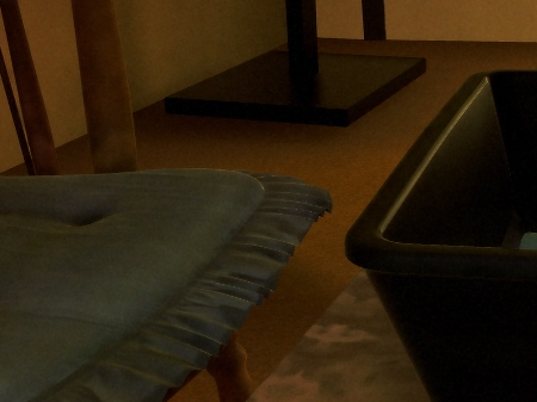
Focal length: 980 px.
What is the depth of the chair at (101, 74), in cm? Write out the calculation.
Physical size ≈ 3.8 cm
Opposite edges: (80, 77), (126, 71)
Size in the image = √((126 − 80)² + (77 − 71)²) = 46 px
Depth = focal length × physical size / size in the image = 980 × 3.8 / 46 = 81.0 cm
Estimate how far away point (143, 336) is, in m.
0.53
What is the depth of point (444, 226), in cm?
25.0
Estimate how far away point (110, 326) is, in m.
0.53
